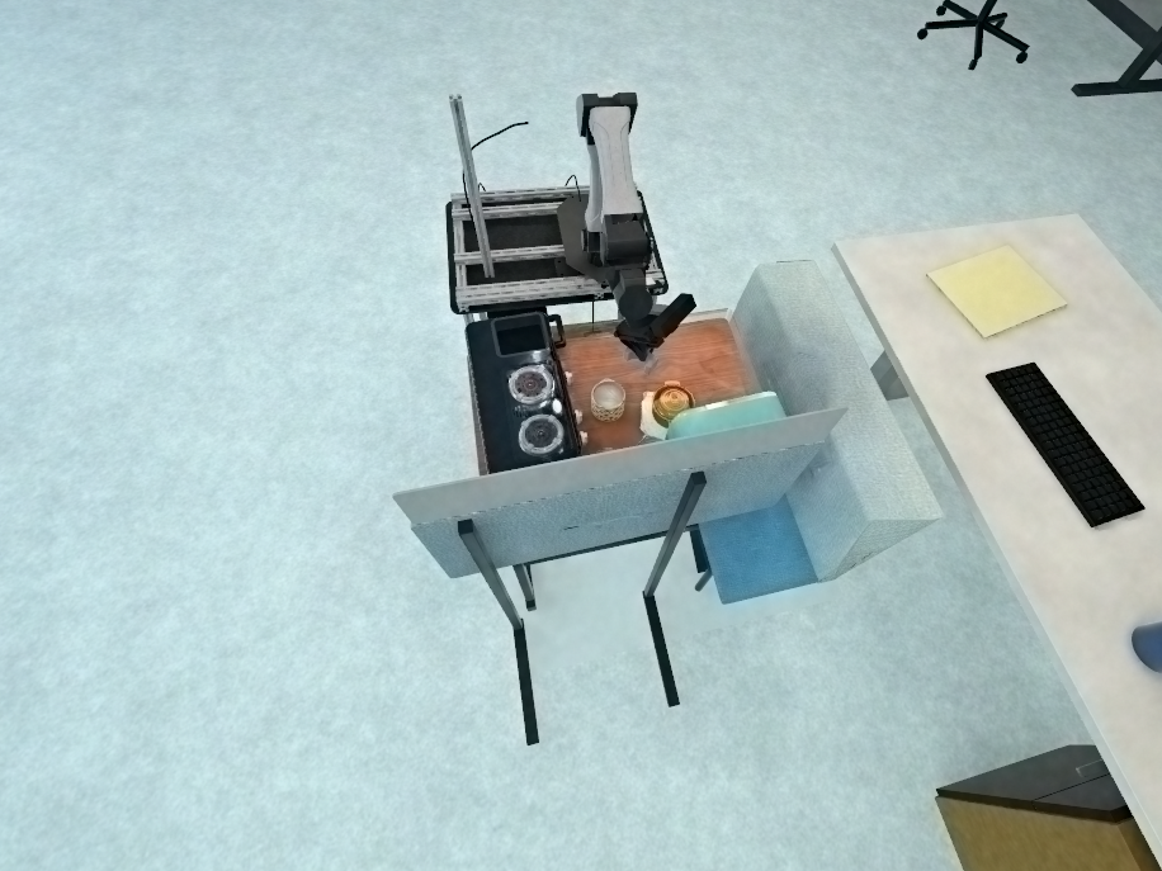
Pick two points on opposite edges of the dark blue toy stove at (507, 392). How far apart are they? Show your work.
True size ≈ 17.9 cm
Edges: (475, 398), (566, 384)
Size in pixels = √((566 - 475)² + (398 - 384)²) = 92 px
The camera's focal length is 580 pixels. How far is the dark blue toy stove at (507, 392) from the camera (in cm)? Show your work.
Distance from the camera = focal length × true size / size in pixels = 580 × 17.9 / 92 = 112.8 cm
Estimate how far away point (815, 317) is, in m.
1.255
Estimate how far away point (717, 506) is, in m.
1.150
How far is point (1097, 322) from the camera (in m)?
1.417
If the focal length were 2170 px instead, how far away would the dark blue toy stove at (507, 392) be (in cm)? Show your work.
Distance from the camera = focal length × true size / size in pixels = 2170 × 17.9 / 92 = 422.2 cm
